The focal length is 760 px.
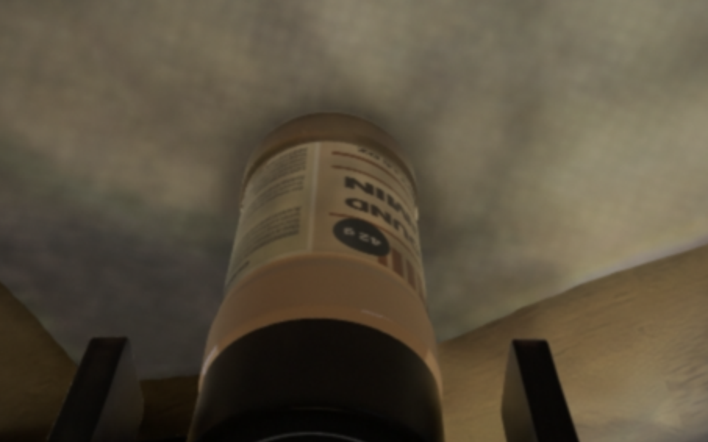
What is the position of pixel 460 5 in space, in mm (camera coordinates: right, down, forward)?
(25, -51, 180)

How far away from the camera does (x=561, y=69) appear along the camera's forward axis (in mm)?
187

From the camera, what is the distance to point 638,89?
0.187 meters

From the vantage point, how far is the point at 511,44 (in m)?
0.184

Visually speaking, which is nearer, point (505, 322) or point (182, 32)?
point (182, 32)

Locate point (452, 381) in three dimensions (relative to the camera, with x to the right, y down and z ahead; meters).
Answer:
(0.033, 0.054, 0.254)

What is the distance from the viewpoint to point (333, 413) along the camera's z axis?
111 millimetres

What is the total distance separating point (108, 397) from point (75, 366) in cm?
12.7

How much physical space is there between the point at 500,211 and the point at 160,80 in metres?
0.094

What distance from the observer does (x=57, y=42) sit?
0.603 feet

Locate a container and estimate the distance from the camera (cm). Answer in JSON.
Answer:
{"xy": [332, 221], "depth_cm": 15.2}

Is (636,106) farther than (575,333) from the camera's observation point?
No

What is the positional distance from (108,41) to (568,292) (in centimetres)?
15.0

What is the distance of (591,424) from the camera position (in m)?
0.266

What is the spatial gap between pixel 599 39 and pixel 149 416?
190mm

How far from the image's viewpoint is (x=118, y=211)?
0.672 feet

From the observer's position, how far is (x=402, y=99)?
0.636 feet

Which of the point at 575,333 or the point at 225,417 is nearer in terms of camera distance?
the point at 225,417
